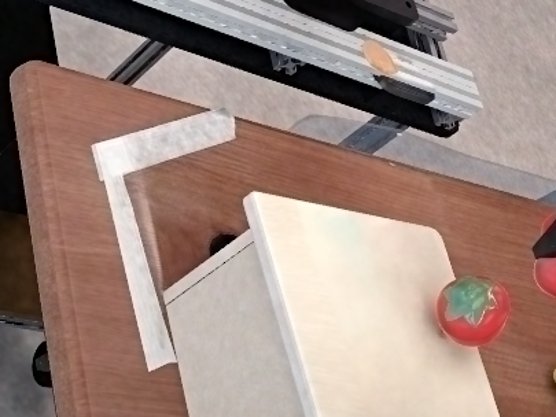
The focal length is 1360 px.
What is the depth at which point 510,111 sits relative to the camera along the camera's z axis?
8.621 ft

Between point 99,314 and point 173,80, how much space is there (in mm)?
1270

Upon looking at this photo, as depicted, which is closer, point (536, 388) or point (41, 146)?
point (41, 146)

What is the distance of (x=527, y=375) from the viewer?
99.4 centimetres

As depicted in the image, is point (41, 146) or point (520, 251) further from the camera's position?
point (520, 251)

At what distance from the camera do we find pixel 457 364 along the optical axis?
0.764 metres

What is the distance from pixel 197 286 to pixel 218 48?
0.286 meters

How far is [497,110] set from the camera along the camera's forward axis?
8.523 ft

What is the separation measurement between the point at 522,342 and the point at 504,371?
4.2 cm

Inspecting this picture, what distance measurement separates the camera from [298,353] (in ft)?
2.234

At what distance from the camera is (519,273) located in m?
1.056

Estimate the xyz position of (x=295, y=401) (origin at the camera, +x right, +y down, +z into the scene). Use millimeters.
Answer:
(9, 98, 690)

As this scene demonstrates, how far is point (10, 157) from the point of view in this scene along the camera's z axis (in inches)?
55.05

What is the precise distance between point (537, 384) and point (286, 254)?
35.5 cm

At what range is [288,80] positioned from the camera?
1044 millimetres

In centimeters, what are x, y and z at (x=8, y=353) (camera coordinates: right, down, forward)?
(-30.7, 16.5, 154.0)

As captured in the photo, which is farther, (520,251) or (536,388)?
(520,251)
